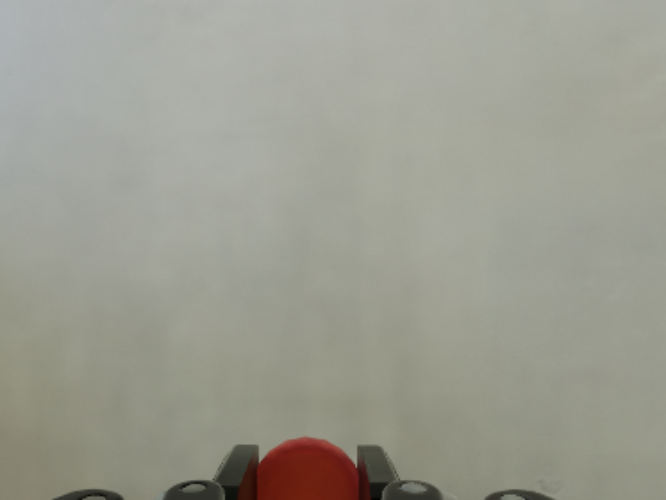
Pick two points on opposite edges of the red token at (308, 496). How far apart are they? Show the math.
True span ≈ 2.9 cm
Edge pixels: (257, 495), (358, 498)
Apparent span = √((358 − 257)² + (498 − 495)²) = 101 px
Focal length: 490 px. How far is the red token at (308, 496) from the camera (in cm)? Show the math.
Distance = focal length × true span ÷ apparent span = 490 × 2.9 ÷ 101 = 14.1 cm
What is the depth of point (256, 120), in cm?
29.8
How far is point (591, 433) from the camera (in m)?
0.27
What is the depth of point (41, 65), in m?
0.32
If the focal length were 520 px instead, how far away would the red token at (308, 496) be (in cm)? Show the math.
Distance = focal length × true span ÷ apparent span = 520 × 2.9 ÷ 101 = 14.9 cm
